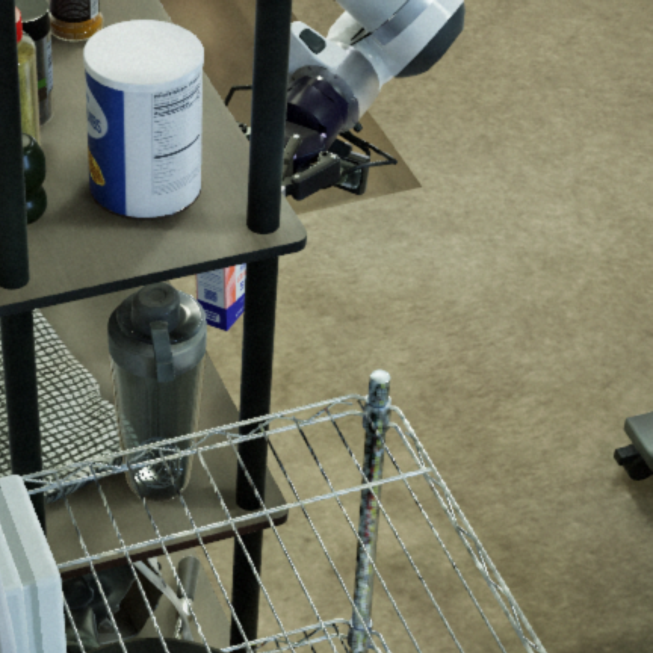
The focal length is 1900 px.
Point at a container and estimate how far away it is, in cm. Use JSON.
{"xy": [160, 171], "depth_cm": 163.4}
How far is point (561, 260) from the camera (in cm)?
331.9
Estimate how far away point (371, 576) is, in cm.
178.2
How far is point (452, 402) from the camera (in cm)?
306.2
